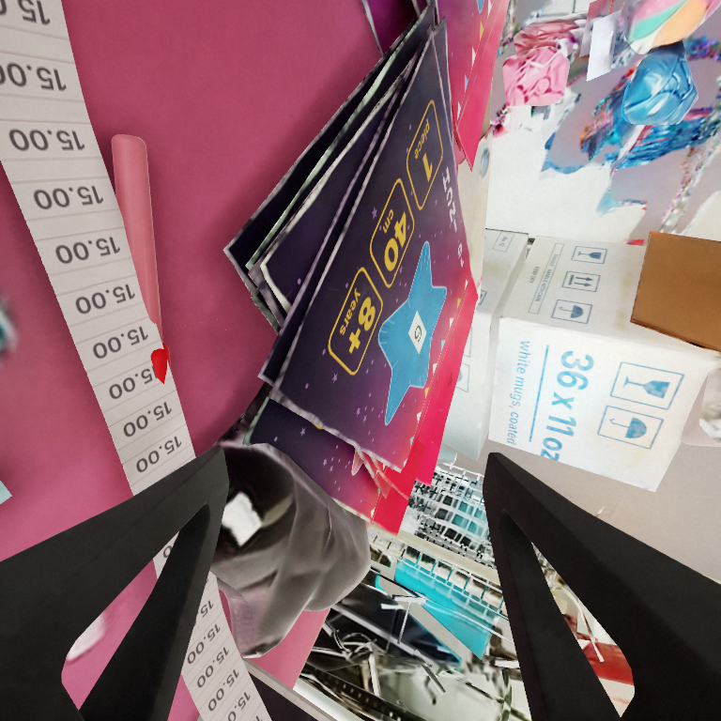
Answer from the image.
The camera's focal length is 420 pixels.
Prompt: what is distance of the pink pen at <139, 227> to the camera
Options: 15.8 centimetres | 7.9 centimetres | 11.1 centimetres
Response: 11.1 centimetres

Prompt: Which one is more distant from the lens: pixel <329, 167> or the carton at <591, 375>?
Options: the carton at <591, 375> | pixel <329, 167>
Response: the carton at <591, 375>

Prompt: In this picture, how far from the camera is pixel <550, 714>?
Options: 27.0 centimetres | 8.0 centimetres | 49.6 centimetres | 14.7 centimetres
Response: 8.0 centimetres

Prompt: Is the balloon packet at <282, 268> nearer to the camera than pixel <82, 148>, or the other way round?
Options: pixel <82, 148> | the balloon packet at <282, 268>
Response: pixel <82, 148>

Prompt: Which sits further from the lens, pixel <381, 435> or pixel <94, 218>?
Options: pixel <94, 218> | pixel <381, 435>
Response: pixel <381, 435>

